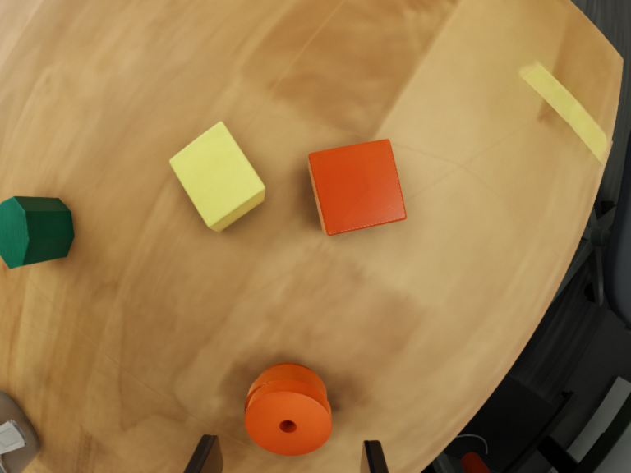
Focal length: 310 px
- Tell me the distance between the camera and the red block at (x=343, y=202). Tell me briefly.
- 11.4 centimetres.
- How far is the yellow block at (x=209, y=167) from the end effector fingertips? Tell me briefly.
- 12.6 centimetres away.
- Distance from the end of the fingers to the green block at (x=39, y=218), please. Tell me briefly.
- Approximately 17.0 centimetres.
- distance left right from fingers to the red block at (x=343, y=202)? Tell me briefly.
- It's 2.2 centimetres to the right.
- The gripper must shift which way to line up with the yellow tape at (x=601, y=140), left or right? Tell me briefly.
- right
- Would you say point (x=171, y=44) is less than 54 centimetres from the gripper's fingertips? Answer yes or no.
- Yes.
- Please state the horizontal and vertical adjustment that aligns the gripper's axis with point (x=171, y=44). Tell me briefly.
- Go 7.1 centimetres to the left and 20.2 centimetres up.
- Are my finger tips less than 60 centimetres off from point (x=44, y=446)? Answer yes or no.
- Yes.
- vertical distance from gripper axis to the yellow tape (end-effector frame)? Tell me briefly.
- Estimate: 16.1 centimetres up.
